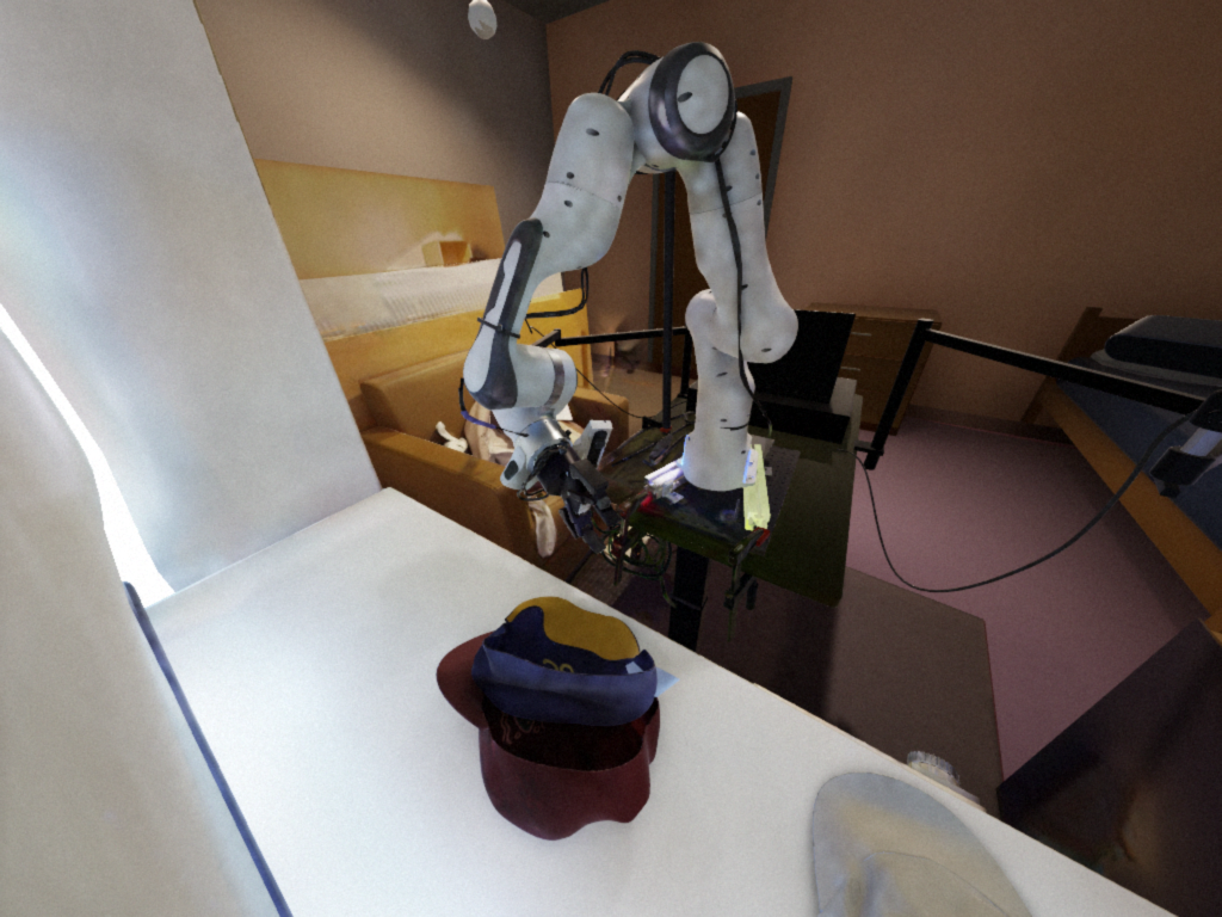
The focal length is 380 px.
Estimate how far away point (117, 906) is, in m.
0.123
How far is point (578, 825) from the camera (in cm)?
33.5
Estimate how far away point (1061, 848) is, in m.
0.763
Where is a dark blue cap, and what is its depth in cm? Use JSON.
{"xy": [578, 646], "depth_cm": 50.3}
